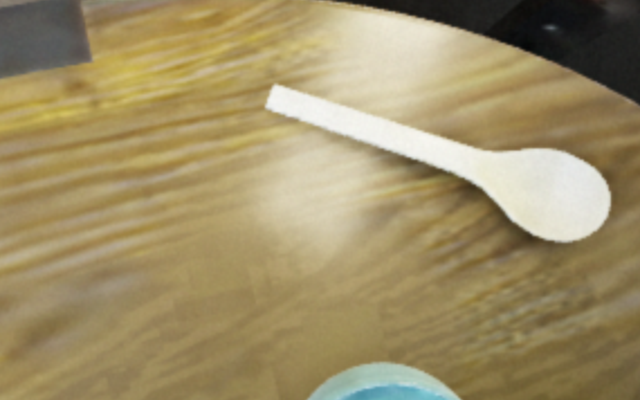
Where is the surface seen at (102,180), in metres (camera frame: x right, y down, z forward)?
(-0.087, -0.007, 0.213)

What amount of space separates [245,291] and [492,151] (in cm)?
12.0

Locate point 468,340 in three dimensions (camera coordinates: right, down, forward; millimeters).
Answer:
(62, 59, 226)

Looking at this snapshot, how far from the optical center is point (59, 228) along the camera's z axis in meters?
0.21

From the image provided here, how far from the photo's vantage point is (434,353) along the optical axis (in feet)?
0.73

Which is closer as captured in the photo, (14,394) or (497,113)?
(14,394)

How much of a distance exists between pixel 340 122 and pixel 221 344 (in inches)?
4.01

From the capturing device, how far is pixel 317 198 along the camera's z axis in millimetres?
223

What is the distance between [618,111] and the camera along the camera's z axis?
0.800ft

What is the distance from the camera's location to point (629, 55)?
1.42 metres

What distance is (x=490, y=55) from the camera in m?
0.24

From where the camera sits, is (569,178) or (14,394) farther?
(569,178)

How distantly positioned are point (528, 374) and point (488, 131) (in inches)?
4.11

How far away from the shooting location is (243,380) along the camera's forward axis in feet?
0.70

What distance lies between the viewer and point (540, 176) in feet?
0.77

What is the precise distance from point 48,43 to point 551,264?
8.88 inches
